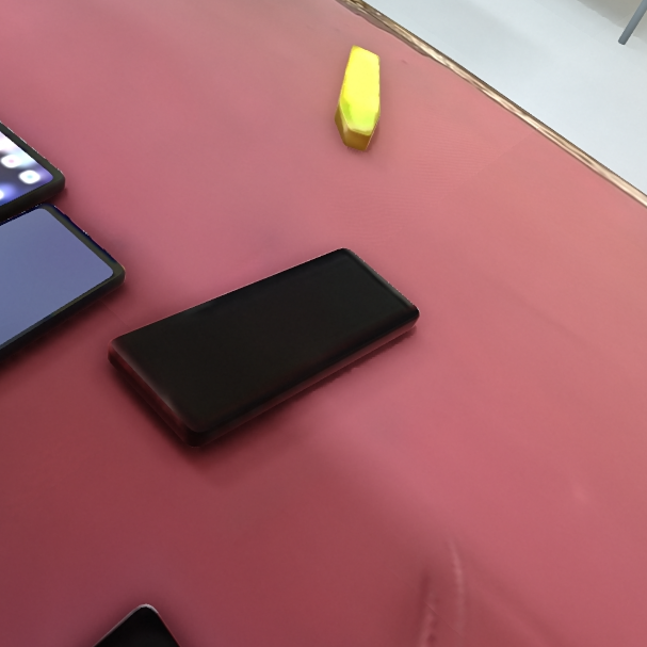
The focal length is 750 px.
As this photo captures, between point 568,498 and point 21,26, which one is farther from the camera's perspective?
point 21,26

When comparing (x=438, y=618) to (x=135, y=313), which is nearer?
(x=438, y=618)

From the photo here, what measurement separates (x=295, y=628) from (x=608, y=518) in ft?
0.60

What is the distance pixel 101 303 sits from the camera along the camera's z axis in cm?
40.5

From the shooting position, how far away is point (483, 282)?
1.610 ft

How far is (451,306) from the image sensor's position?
0.47 m

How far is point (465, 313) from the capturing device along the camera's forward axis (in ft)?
1.54

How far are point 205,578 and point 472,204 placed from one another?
331mm

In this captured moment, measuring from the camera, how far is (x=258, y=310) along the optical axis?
1.346 feet

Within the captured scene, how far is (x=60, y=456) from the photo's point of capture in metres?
0.35

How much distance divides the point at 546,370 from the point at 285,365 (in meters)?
0.17

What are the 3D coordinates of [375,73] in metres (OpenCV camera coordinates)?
(0.041, -0.196, 0.586)

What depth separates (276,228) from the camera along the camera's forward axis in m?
0.47

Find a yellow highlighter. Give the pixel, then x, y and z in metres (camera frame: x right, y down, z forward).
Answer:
[364, 75], at (0.031, -0.192, 0.578)

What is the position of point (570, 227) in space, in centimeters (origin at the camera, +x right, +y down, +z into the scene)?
(18.3, -7.1, 55.2)

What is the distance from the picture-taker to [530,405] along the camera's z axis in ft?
1.43

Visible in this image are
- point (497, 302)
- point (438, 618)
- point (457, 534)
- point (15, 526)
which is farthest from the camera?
point (497, 302)

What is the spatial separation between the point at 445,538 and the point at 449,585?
23mm

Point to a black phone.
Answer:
[329, 303]
